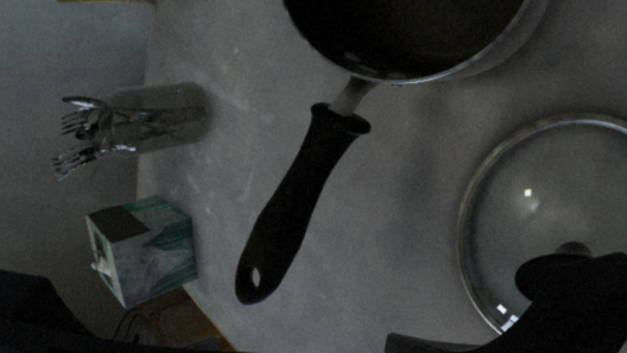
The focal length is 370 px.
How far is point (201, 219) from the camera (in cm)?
50.0
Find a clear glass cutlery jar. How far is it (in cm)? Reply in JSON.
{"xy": [138, 114], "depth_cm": 36.0}
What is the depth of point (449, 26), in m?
0.22
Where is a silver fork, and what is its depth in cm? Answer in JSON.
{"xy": [87, 153], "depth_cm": 37.0}
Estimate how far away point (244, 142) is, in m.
0.40
